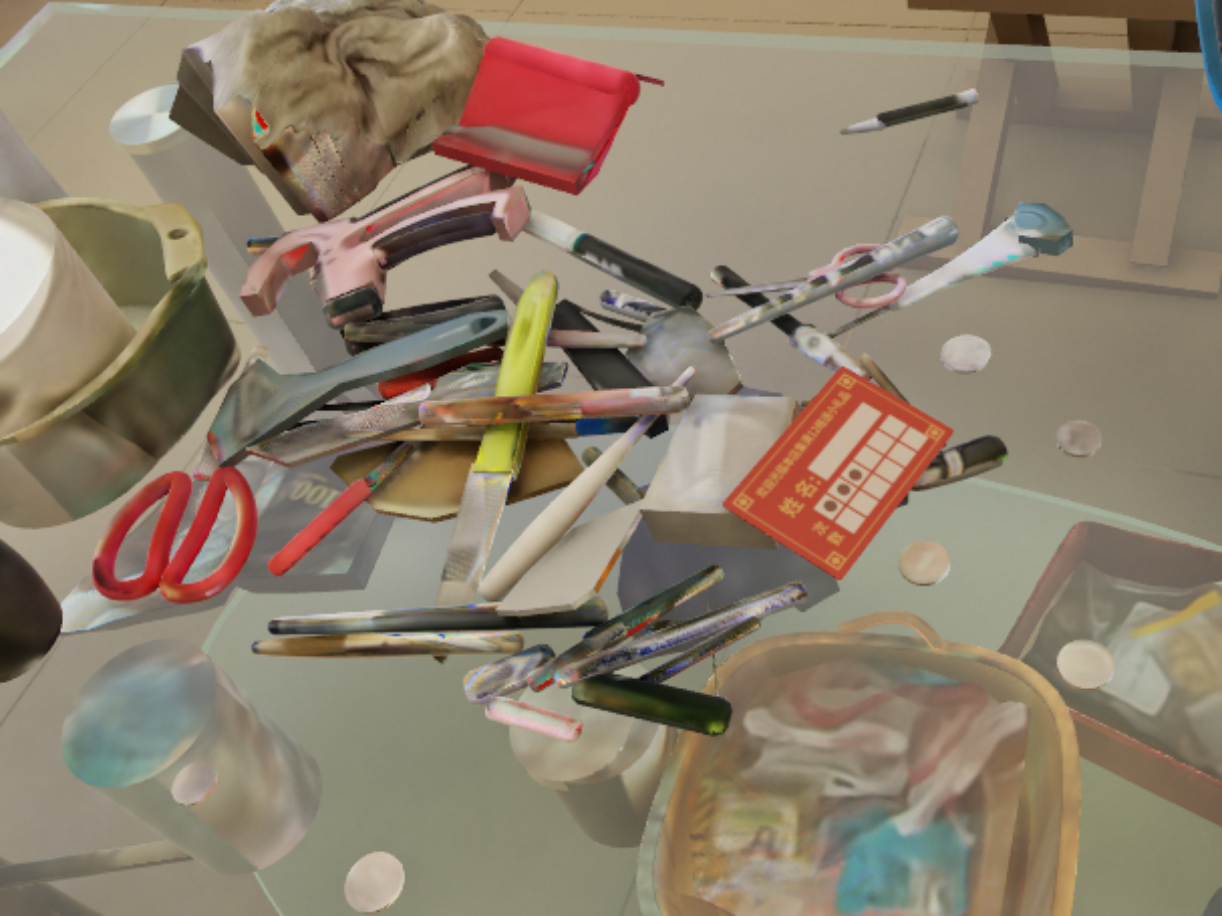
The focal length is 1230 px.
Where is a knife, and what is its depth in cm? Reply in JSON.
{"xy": [466, 546], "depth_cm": 51.3}
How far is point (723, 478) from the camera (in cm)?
49.2
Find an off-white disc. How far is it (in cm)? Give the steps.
Position in the image: (1094, 669)
Endpoints: (1056, 665), (1115, 665)
Span in the image = 1115 − 1056 = 59 px
Physical span ≈ 2.0 cm
Depth = focal length × physical span / span in the image = 1230 × 2.0 / 59 = 41.7 cm
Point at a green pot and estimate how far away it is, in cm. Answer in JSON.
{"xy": [135, 403], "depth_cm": 56.3}
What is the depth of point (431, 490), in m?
0.544
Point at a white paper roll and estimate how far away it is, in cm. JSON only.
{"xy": [5, 367], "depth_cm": 50.3}
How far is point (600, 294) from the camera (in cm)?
59.4
